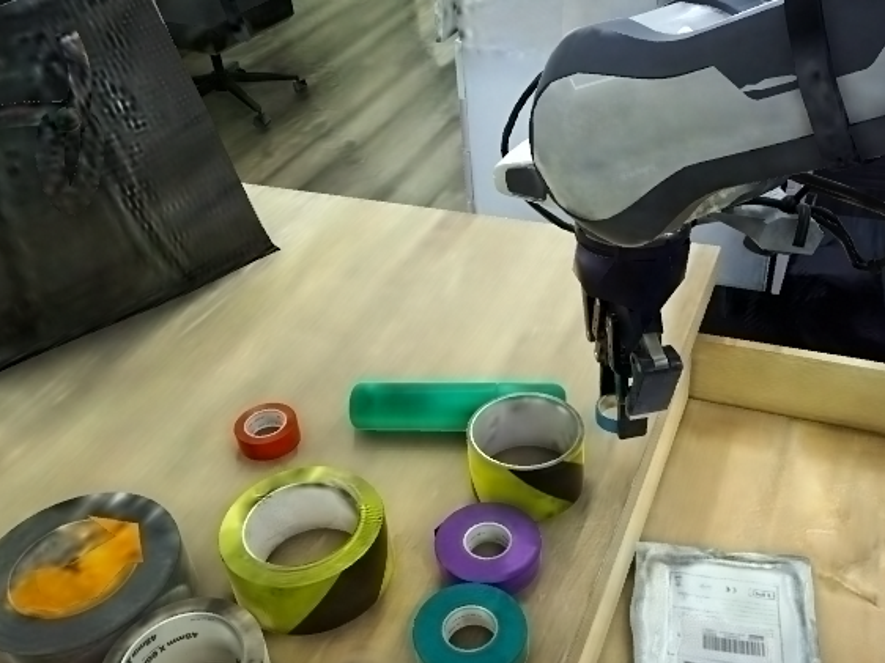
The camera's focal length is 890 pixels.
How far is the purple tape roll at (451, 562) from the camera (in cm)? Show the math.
True span ≈ 7.3 cm
Opposite edges: (435, 548), (541, 548)
Apparent span = 541 − 435 = 106 px
Distance from the camera = focal length × true span ÷ apparent span = 890 × 7.3 ÷ 106 = 61.3 cm
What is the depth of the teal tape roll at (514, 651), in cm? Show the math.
True span ≈ 7.0 cm
Opposite edges: (416, 649), (527, 630)
Apparent span = √((527 − 416)² + (649 − 630)²) = 113 px
Distance from the camera = focal length × true span ÷ apparent span = 890 × 7.0 ÷ 113 = 55.1 cm
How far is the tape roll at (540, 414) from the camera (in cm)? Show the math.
True span ≈ 8.2 cm
Opposite edges: (469, 456), (583, 456)
Apparent span = 583 − 469 = 114 px
Distance from the camera = focal length × true span ÷ apparent span = 890 × 8.2 ÷ 114 = 64.0 cm
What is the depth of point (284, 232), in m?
1.03
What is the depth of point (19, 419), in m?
0.79
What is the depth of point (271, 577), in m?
0.57
